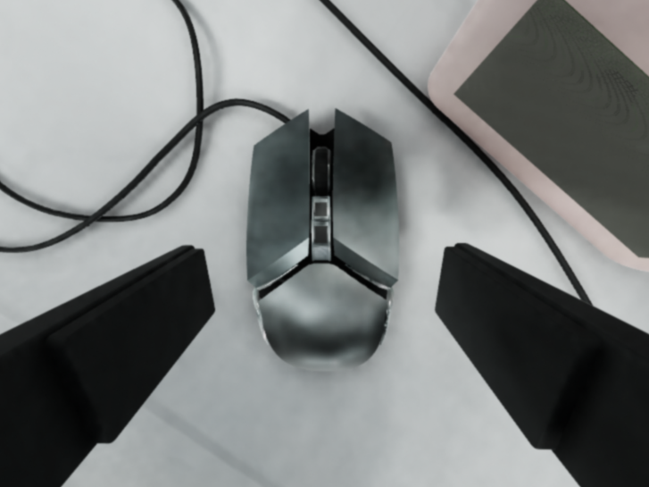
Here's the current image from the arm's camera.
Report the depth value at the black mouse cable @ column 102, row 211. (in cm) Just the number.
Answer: 12.0
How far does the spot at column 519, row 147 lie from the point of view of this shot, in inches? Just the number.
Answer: 4.0
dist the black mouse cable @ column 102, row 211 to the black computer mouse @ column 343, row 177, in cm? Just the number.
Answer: 12.1
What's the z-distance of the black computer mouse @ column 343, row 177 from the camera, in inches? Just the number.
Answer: 3.8
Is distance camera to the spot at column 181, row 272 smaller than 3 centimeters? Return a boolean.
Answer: False
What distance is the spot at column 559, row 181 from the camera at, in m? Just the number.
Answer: 0.102
